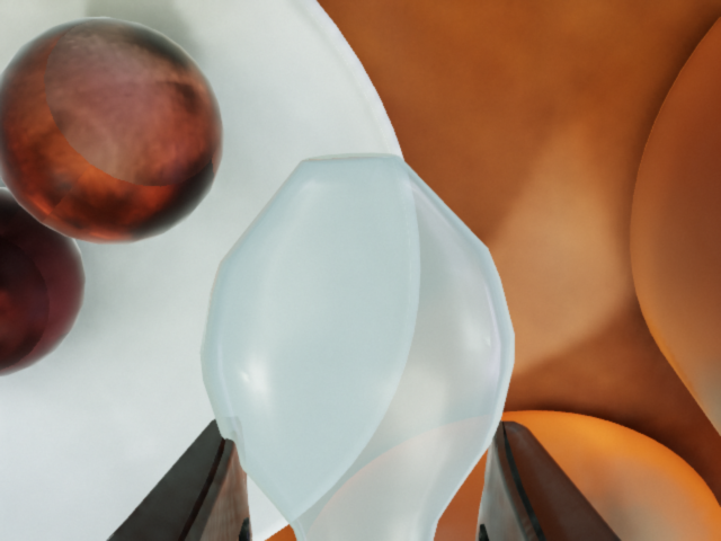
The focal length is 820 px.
How much more depth does the reddish-brown ball located at (86, 134) have than the plastic spoon located at (337, 333)?
(A) 42 mm
(B) 65 mm

B

Please verify whether the lens is less than 100 mm from the surface at (148, 260).
(A) Yes
(B) No

B

From the camera, how far is the surface at (37, 304)?
(A) 43 mm
(B) 115 mm
(C) 70 mm
(D) 189 mm

D

So how far away from us is the surface at (505, 6) in this picture?
(A) 719 mm
(B) 379 mm
(C) 200 mm

C

Which is closer to where the photo was taken from, the surface at (172, 239) or the surface at (177, 182)?
(A) the surface at (172, 239)
(B) the surface at (177, 182)

B

